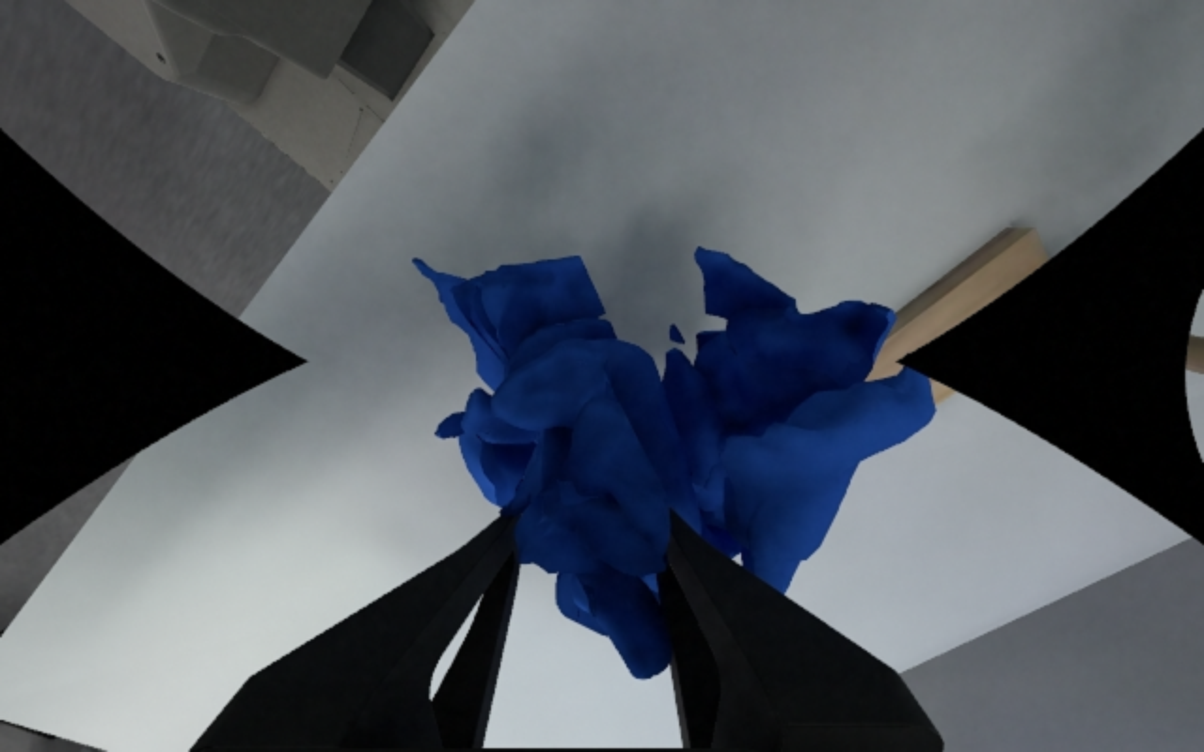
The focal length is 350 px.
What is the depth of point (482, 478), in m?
0.15
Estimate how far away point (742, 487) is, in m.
0.07
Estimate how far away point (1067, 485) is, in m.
0.33
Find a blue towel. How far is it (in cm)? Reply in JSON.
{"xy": [625, 431], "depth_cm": 9.4}
